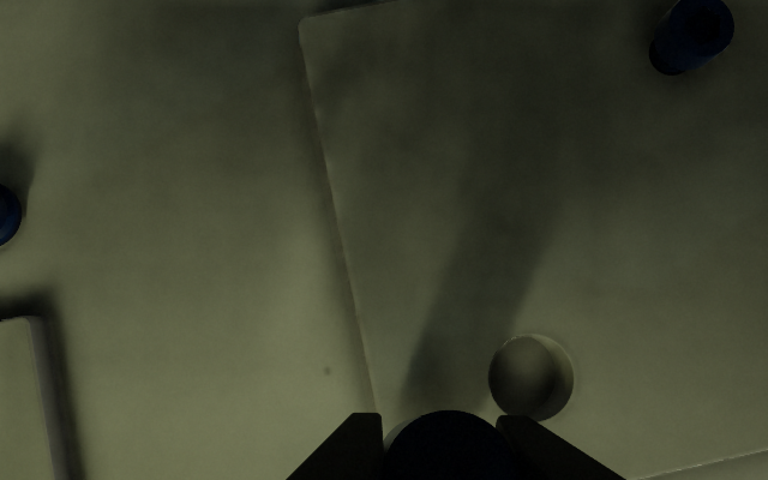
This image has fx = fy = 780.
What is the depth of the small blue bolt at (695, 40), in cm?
14.4
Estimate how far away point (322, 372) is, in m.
0.17
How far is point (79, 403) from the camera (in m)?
0.16
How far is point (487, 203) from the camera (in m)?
0.16
